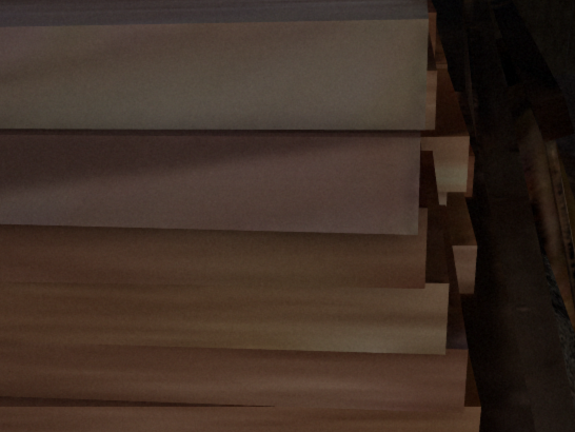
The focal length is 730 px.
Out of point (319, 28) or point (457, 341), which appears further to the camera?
point (457, 341)

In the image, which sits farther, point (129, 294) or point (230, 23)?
point (129, 294)

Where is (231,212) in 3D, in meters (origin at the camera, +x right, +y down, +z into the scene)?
(-0.011, -0.001, 0.138)

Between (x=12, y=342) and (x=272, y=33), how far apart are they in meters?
0.108

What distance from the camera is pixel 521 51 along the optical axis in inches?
20.03

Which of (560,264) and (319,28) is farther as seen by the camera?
(560,264)

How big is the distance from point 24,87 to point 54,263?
0.044m

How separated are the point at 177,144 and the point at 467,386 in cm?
10.0

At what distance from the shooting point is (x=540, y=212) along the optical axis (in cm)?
55.7

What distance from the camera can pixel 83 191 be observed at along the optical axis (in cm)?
14.1

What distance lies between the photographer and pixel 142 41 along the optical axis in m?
0.127

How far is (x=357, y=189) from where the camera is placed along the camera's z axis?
131 millimetres

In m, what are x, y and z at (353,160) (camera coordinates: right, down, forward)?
(0.012, -0.010, 0.129)

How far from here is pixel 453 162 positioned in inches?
9.04

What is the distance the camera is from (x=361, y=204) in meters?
0.133

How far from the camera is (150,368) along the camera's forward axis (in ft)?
0.591

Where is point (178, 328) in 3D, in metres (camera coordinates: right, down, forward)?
(-0.025, 0.026, 0.170)

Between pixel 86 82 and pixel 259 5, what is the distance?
0.113 feet

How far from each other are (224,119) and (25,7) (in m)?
0.048

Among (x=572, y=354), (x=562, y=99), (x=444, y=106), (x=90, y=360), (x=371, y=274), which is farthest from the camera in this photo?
(x=572, y=354)

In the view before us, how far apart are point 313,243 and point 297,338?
2.8cm

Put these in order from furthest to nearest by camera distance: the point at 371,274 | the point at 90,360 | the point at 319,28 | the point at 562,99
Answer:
the point at 562,99, the point at 90,360, the point at 371,274, the point at 319,28

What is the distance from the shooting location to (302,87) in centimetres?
12.6
